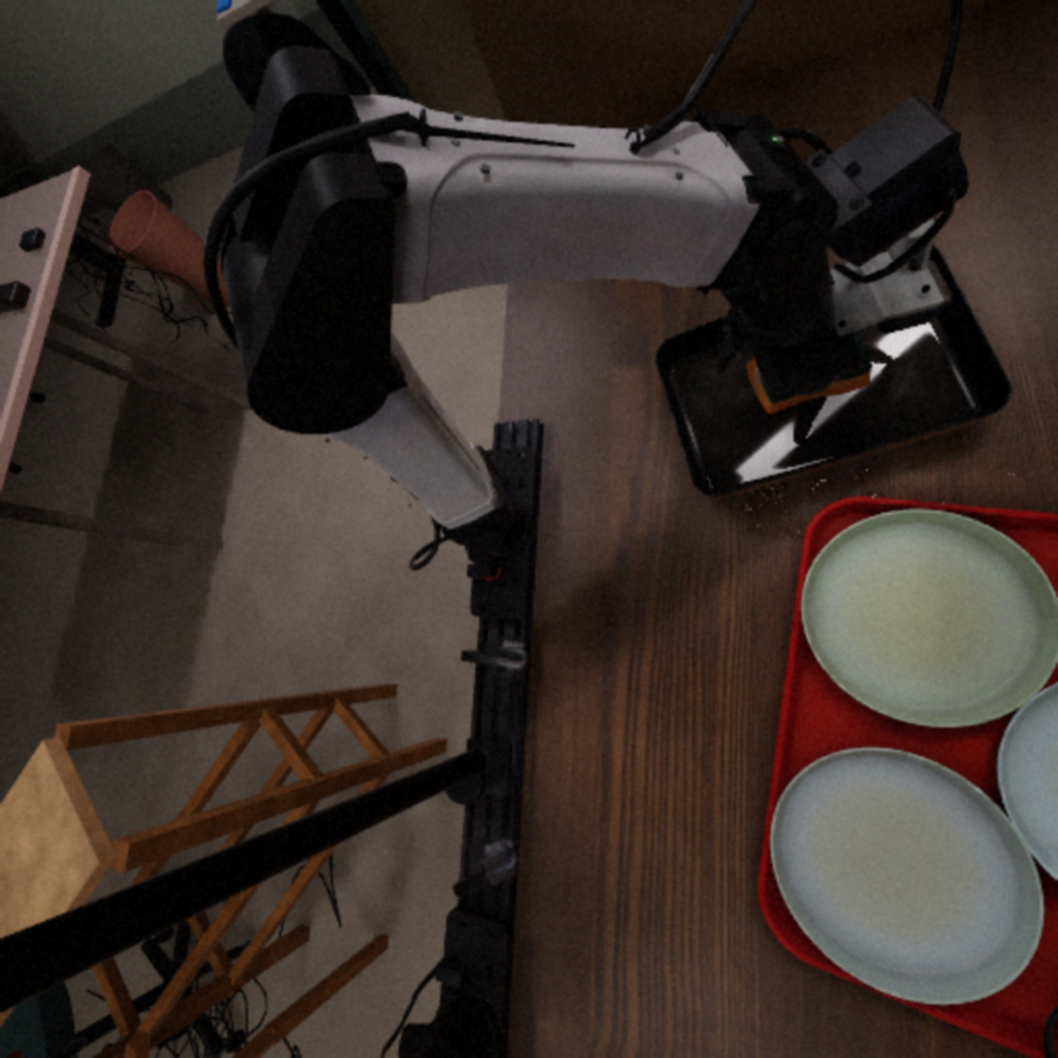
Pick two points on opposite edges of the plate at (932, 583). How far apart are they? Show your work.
Real size ≈ 18.5 cm
Edge pixels: (929, 510), (929, 726)
Size in the image = 726 − 510 = 216 px
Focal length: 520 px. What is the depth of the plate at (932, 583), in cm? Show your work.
Depth = focal length × real size ÷ size in the image = 520 × 18.5 ÷ 216 = 44.5 cm
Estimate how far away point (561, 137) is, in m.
0.224
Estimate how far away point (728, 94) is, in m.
0.644
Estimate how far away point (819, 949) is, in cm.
44.4
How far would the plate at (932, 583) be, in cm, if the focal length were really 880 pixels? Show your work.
Depth = focal length × real size ÷ size in the image = 880 × 18.5 ÷ 216 = 75.4 cm
